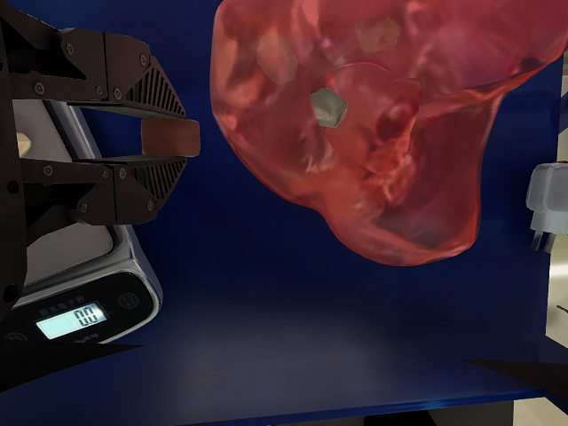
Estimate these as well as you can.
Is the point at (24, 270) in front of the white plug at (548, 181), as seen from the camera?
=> yes
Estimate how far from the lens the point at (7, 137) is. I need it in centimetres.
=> 6.7 cm
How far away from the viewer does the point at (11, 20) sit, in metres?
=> 0.086 m
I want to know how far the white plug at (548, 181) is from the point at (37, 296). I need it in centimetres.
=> 41.5 cm
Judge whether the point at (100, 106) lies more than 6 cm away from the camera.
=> yes
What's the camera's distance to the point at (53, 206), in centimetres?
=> 10.4 cm
